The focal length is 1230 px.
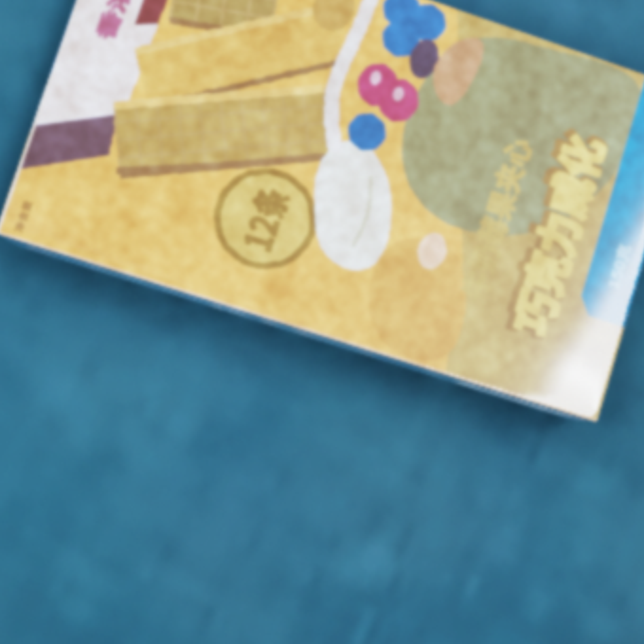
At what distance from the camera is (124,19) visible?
0.980ft

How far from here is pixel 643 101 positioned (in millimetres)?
304

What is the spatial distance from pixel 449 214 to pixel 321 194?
3.2cm

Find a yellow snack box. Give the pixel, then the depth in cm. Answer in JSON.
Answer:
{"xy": [161, 84], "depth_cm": 29.8}

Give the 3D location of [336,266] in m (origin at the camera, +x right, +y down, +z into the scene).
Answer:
(0.003, -0.014, 0.298)

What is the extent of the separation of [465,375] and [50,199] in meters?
0.107

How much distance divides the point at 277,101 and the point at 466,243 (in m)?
0.057

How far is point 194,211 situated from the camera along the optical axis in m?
0.297

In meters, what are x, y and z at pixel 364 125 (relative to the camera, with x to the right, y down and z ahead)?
(0.010, -0.048, 0.300)

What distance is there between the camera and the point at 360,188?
0.300m

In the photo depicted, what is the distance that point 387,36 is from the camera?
0.990 feet

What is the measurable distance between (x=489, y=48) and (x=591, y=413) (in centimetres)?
9.4

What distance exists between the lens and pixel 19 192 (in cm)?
29.6

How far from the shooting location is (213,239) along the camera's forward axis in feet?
0.975

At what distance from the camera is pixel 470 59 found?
0.303 metres
